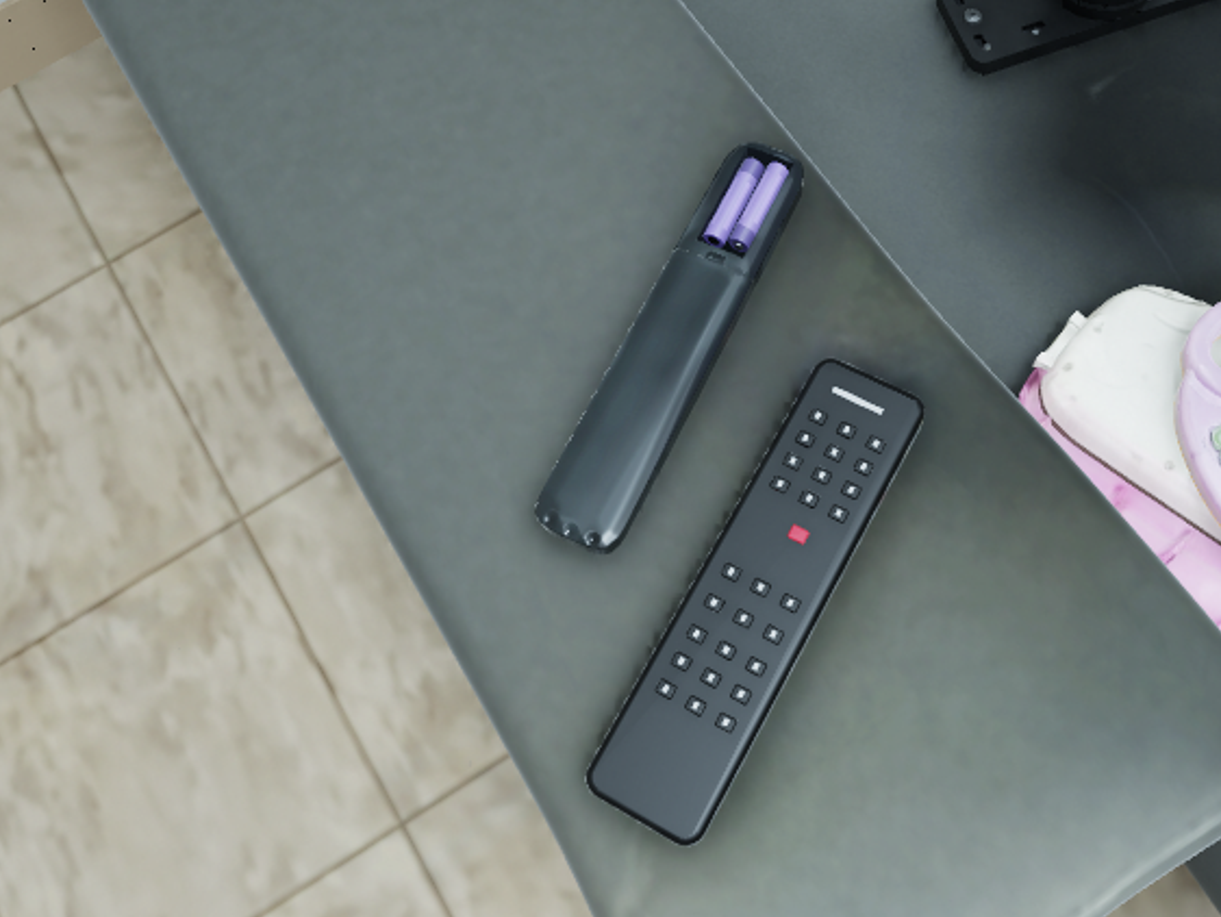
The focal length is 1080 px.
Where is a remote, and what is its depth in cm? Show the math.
Position in the image: (678, 739)
Edge pixels: (636, 820), (873, 376)
Apparent span = √((873 − 636)² + (820 − 376)²) = 503 px
Real span ≈ 19.9 cm
Depth = focal length × real span / apparent span = 1080 × 19.9 / 503 = 42.7 cm
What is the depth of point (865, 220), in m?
0.67
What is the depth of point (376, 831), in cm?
99.5
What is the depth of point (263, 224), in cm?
51.9
